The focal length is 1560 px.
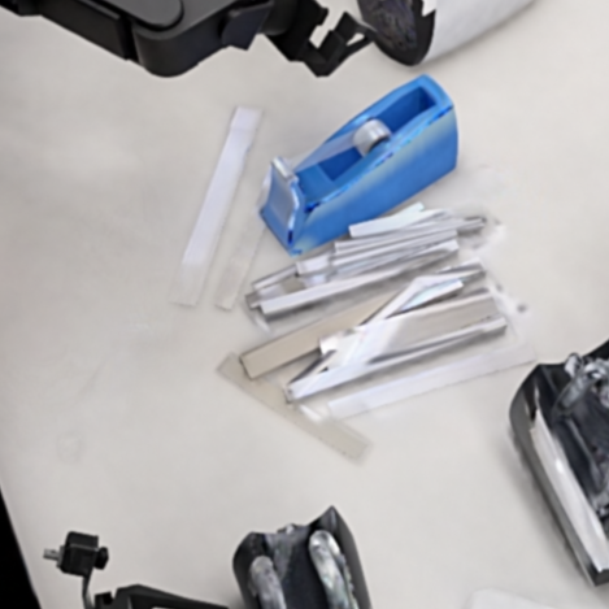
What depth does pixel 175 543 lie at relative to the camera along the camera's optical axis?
1.481 meters

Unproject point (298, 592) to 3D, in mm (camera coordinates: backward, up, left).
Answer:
(-1320, -244, 5)

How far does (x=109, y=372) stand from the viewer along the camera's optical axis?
5.175 feet

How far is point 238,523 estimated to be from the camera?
4.881ft

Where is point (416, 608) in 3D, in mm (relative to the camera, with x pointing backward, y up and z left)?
(-1437, -281, -103)

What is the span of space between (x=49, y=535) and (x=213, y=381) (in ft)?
0.723

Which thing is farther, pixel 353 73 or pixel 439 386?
pixel 353 73

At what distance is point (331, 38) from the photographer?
1.493m

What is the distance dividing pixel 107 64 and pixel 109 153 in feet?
0.414

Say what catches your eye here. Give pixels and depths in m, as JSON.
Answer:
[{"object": "blue tape dispenser", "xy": [314, 200], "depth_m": 1.605}]

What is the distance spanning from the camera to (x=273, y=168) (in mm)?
1583

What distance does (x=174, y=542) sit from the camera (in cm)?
148.1

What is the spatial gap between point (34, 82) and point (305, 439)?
1.789ft

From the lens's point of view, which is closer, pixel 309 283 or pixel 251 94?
pixel 309 283

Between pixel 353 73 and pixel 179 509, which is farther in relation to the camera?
pixel 353 73

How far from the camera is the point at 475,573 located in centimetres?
145.2

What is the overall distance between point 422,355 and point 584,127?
13.62 inches

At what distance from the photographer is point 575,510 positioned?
1.379m
